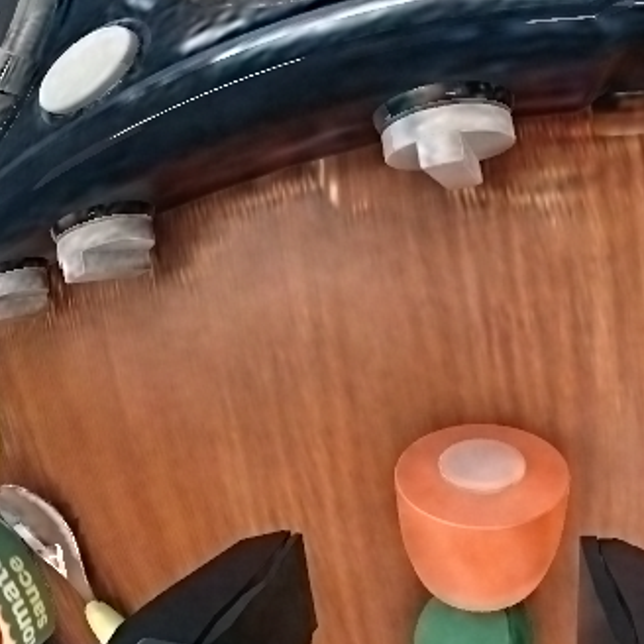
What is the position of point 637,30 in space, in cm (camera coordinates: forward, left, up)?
(7.3, -5.0, 5.7)

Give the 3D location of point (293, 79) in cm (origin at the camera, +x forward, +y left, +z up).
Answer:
(9.2, 0.8, 4.5)

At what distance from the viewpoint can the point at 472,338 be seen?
0.124 metres

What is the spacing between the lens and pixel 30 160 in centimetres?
11.5

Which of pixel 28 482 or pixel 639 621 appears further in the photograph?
pixel 28 482

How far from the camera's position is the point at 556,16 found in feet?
0.243

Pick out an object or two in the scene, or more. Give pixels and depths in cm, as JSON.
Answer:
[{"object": "white stove button", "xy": [81, 69], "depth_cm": 10.6}, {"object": "stove knob", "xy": [482, 130], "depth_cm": 9.3}, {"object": "green handled spoon", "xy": [20, 513], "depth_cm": 17.7}]

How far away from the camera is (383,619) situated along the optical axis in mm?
139

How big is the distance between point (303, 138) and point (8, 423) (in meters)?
0.161

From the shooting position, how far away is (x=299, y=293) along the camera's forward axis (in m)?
0.138

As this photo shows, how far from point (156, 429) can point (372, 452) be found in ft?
0.232

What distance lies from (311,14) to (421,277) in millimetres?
68

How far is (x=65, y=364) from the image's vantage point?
6.72 inches

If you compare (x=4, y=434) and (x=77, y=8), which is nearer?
(x=77, y=8)

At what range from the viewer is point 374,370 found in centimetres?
13.3

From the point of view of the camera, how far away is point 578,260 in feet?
0.372

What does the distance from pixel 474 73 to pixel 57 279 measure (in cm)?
14.6
